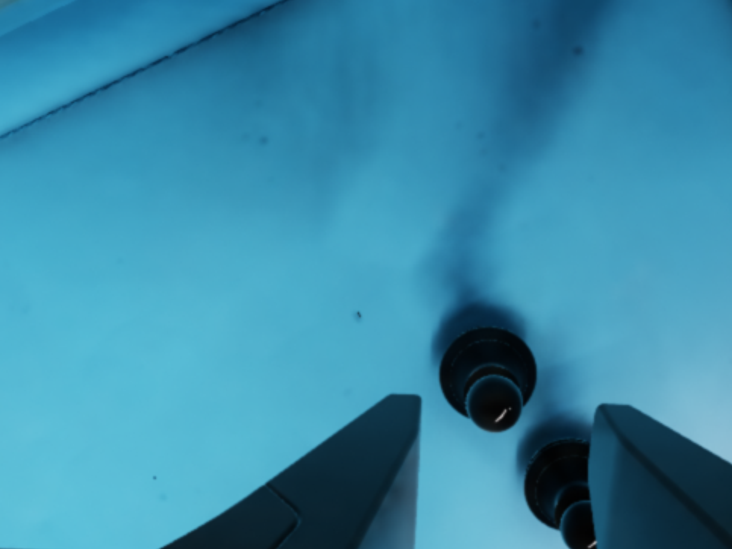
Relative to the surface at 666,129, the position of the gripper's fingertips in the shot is lower.
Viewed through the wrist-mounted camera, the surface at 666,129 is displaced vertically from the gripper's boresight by 3.2 cm up.
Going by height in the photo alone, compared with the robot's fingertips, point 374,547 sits lower.
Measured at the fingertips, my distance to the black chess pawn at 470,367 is 2.8 cm.
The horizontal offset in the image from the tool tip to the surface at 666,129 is 2.7 cm right.
